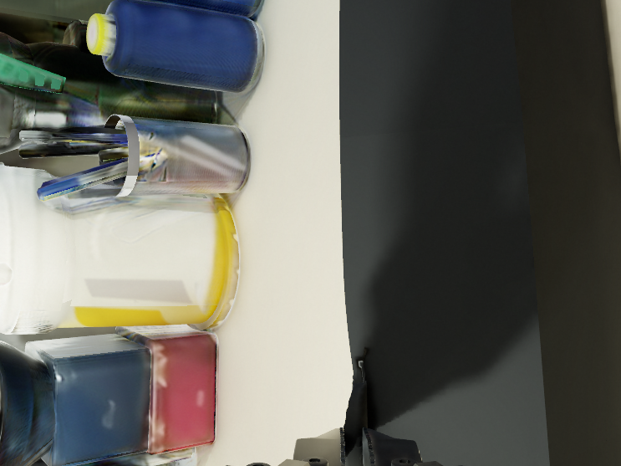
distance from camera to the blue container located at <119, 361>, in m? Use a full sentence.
Relative to the camera, the blue container located at <119, 361> sits at a depth of 0.524 meters.
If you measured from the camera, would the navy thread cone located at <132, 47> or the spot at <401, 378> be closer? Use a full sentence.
Of the navy thread cone located at <132, 47> and the spot at <401, 378>, the camera is closer to the spot at <401, 378>.
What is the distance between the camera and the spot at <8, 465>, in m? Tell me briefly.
The spot at <8, 465> sits 0.467 meters from the camera.
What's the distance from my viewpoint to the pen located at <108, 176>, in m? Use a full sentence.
The photo places the pen located at <108, 176> at a depth of 0.477 meters.
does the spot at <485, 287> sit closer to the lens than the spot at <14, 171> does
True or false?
true
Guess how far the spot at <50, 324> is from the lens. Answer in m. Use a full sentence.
The spot at <50, 324> has a depth from the camera of 0.486 meters.
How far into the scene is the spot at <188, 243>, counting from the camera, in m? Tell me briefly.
The depth of the spot at <188, 243> is 0.520 meters.
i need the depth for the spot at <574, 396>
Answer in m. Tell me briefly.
The spot at <574, 396> is at a depth of 0.244 meters.
